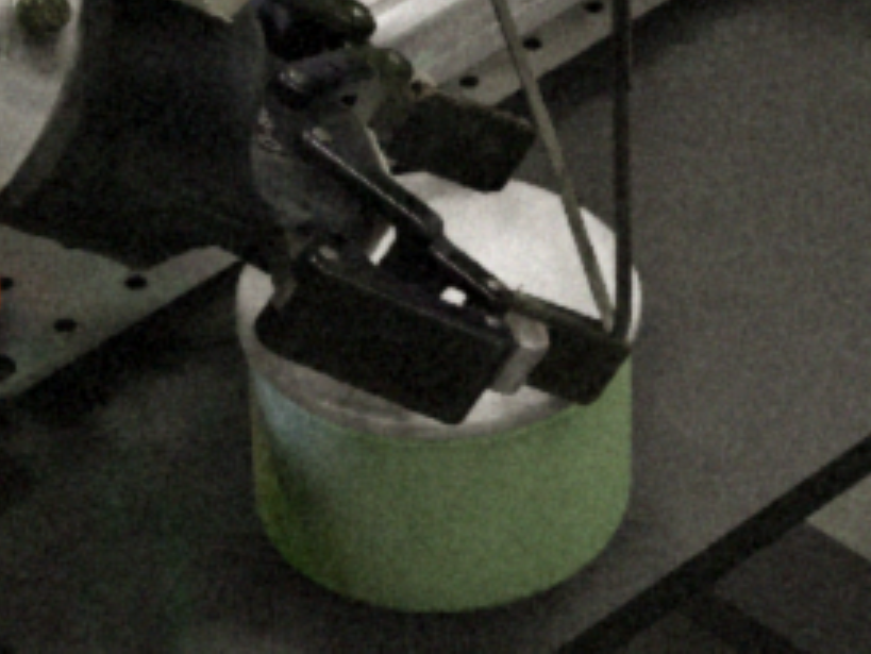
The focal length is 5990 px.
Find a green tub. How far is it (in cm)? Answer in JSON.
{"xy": [550, 473], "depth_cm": 152.9}
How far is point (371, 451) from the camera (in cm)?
151.3
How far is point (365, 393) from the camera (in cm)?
150.9
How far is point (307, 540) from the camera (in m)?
1.544
